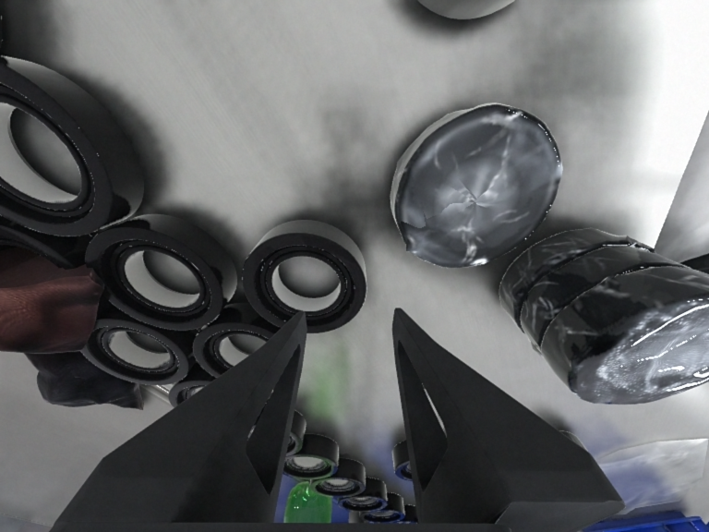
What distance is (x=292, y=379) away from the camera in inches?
3.78

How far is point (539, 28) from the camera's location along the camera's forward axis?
0.094 m

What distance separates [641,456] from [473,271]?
0.403 meters

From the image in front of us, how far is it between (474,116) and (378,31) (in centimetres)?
5.3

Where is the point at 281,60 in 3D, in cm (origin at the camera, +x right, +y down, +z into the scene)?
(-3.2, -8.8, 9.9)

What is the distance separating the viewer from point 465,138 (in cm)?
9.5

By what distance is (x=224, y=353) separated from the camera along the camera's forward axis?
0.177 metres

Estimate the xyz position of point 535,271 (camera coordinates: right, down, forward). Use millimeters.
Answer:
(104, 3, 133)

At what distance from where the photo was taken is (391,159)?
0.393 ft

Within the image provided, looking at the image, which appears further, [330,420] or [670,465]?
[670,465]

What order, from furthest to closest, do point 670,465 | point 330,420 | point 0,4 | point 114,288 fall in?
point 670,465
point 330,420
point 114,288
point 0,4

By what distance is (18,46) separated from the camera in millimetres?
97

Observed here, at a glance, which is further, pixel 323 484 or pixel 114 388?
pixel 323 484

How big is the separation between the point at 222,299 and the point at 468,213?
145 millimetres

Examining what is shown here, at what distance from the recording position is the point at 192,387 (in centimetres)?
19.4

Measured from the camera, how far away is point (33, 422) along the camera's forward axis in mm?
257

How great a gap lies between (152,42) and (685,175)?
26.6cm
